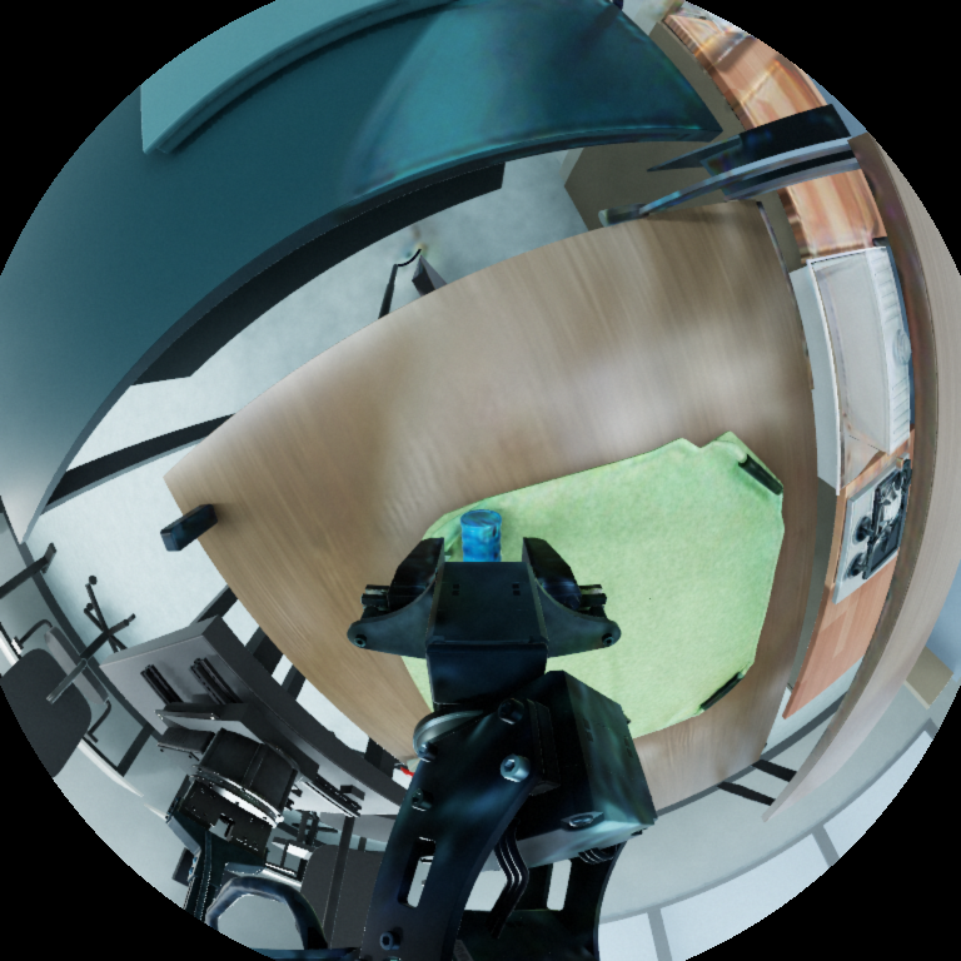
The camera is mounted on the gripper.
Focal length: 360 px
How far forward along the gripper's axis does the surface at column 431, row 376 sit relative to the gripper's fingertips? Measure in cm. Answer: About 2.9cm.
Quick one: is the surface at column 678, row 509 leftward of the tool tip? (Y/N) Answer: N.
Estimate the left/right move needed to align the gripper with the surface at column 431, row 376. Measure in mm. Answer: 27mm left.
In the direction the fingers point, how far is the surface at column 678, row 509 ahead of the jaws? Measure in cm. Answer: About 2.6cm.
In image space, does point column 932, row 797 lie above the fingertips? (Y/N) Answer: N.
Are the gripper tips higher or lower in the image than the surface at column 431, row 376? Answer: Lower.
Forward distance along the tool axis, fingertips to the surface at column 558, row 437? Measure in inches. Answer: About 1.2in.
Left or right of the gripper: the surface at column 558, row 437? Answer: Right.
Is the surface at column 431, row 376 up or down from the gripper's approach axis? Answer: Up.
